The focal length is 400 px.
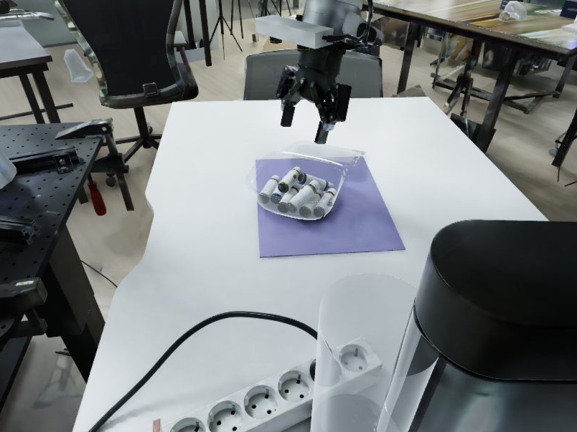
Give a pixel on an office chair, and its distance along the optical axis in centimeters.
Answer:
[113,28], 173.8 centimeters

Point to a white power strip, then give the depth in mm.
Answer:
(243,412), 455 mm

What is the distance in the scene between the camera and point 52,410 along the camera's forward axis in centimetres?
125.3

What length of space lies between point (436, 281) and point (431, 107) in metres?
1.068

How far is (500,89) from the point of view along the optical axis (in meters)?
1.774

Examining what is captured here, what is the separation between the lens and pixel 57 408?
4.121 ft

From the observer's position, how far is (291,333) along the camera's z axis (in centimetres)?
58.3

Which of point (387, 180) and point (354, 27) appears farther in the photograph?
point (387, 180)

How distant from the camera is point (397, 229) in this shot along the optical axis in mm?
763

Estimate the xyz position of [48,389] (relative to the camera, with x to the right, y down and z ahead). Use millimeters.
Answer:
(-738, 534, 1303)

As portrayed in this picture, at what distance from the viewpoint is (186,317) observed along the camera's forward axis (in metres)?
0.604

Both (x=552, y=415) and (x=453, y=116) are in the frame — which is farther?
(x=453, y=116)

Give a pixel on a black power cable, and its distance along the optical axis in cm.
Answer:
[122,400], 48.9 cm

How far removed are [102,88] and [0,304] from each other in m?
1.503

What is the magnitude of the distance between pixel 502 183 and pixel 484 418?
707 mm

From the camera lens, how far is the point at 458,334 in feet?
0.883

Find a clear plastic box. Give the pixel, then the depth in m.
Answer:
[303, 152], 0.913 m

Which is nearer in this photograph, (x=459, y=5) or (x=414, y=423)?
(x=414, y=423)

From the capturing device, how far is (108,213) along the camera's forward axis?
1.981 m

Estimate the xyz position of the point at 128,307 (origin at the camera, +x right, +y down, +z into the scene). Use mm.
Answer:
(-236, 136, 618)
